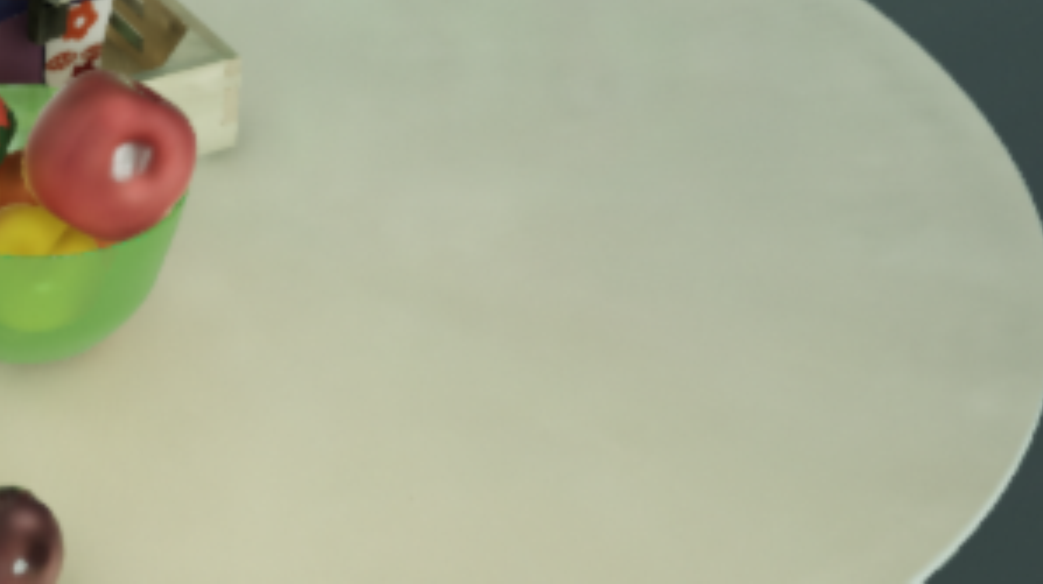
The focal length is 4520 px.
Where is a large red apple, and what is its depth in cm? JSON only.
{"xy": [127, 148], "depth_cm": 207.1}
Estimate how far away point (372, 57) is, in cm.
239.8
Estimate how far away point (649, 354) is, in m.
2.166
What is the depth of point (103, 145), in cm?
207.0
